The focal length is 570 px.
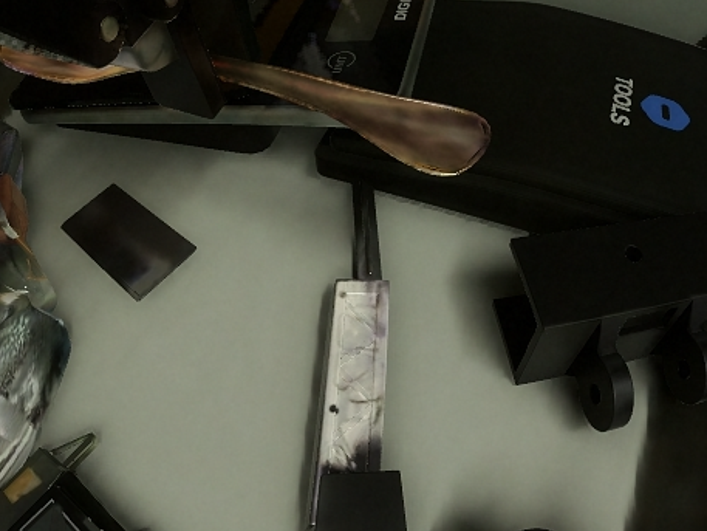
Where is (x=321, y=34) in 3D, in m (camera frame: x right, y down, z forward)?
(-0.012, -0.095, 0.222)

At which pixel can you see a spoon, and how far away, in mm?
(424, 146), 138 mm

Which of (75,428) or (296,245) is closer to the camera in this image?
(75,428)

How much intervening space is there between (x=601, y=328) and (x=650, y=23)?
0.652 feet

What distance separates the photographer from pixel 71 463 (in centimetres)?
15.0

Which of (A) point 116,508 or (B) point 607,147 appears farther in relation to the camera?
(B) point 607,147

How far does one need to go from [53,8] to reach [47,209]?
16.7 centimetres

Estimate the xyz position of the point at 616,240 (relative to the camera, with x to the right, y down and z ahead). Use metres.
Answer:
(0.081, -0.007, 0.163)

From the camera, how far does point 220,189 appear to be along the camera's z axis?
0.228 m

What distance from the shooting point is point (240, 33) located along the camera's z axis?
14.3 cm

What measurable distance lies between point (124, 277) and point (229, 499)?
92 mm

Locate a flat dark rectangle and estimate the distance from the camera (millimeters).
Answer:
(105, 239), 210 millimeters

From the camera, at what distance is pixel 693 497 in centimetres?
14.9

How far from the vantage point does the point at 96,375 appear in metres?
0.178

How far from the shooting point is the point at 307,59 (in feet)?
0.702

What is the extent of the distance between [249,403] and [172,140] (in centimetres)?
13.2

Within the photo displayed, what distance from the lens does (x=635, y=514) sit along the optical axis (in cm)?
14.8

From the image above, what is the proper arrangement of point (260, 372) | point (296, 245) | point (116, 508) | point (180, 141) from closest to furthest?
point (116, 508) < point (260, 372) < point (296, 245) < point (180, 141)

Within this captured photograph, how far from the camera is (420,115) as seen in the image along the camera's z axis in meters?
0.143
